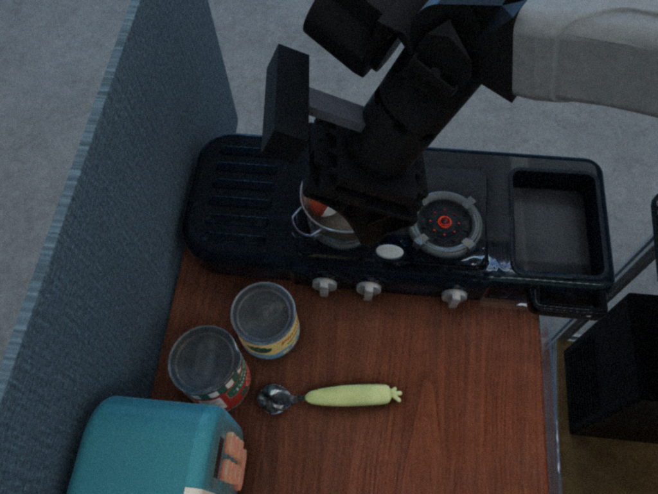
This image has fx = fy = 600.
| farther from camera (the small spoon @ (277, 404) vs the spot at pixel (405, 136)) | the small spoon @ (277, 404) |
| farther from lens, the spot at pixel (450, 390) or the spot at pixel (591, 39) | the spot at pixel (450, 390) |
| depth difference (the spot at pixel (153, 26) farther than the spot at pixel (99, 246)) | 0.074 meters |
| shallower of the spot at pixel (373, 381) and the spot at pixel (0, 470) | the spot at pixel (0, 470) |
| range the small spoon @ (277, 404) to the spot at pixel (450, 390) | 0.179 meters |
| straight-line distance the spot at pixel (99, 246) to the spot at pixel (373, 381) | 0.304 meters |
